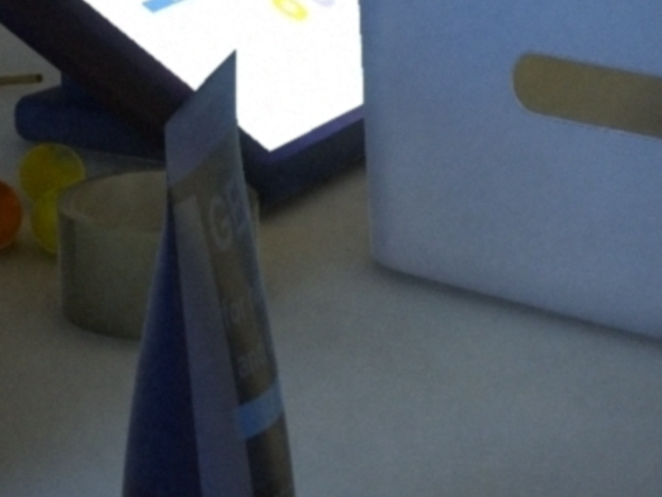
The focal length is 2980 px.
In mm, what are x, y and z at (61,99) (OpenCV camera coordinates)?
(-140, -77, 1548)

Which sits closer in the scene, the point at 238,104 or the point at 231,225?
the point at 231,225

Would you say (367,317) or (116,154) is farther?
(116,154)

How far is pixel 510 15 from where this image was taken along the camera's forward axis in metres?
1.27

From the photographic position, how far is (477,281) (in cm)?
133.9

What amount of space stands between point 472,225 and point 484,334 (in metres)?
0.06

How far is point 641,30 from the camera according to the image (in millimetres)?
1239

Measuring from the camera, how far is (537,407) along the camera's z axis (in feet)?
4.01

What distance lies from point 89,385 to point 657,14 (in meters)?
0.28

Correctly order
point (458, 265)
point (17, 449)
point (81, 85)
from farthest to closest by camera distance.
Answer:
point (81, 85) → point (458, 265) → point (17, 449)

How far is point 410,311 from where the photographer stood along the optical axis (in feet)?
4.35

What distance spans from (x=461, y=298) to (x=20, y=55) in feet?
1.52

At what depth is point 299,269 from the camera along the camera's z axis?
1.38 m

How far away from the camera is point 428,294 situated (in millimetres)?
1346

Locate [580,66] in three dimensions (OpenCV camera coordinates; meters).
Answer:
(0.128, -0.093, 1.525)

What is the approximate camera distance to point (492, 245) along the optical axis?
1.33m

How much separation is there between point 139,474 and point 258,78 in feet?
1.96

